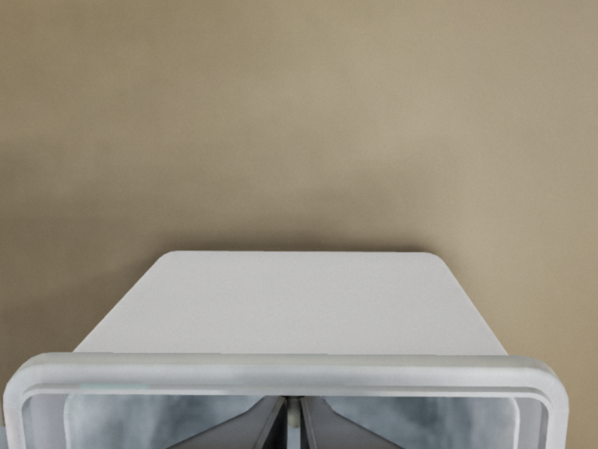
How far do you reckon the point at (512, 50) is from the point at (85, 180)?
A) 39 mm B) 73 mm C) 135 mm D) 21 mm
C
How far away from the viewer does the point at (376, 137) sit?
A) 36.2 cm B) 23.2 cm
B
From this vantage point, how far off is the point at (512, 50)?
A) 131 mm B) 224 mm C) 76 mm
B
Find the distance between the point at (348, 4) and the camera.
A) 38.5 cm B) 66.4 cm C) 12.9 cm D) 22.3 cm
D
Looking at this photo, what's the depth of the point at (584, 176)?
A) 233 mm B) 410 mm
A
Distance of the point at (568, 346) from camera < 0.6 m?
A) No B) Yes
B
